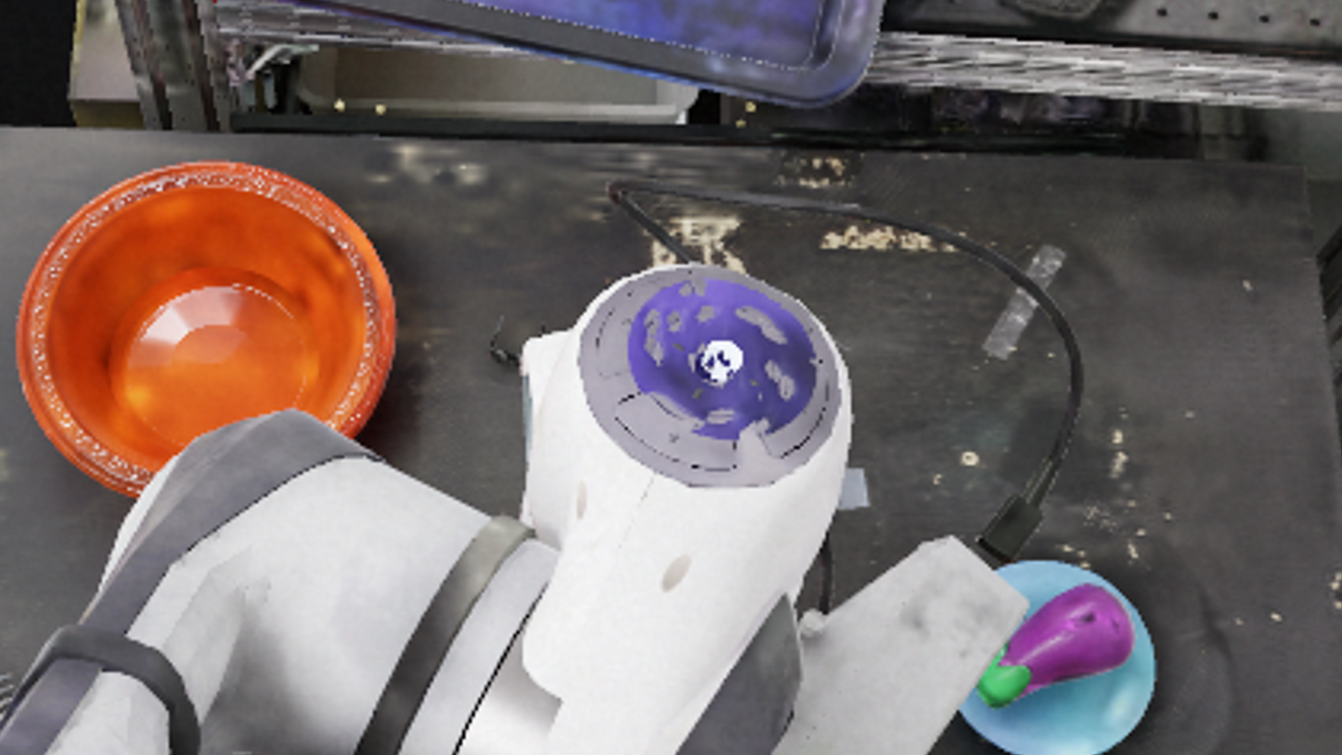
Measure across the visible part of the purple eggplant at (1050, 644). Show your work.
True span: about 3.5 cm
Edges: (1038, 608), (1063, 681)
Span in the image = sqrt((1063 - 1038)^2 + (681 - 608)^2) = 77 px
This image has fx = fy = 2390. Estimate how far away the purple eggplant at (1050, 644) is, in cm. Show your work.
Distance from the camera = focal length * true span / span in the image = 2390 * 3.5 / 77 = 108.6 cm
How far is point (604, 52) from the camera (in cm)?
113.5
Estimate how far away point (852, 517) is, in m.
1.157
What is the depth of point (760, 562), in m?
0.614
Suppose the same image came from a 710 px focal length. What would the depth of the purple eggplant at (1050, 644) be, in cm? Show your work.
Distance from the camera = focal length * true span / span in the image = 710 * 3.5 / 77 = 32.3 cm
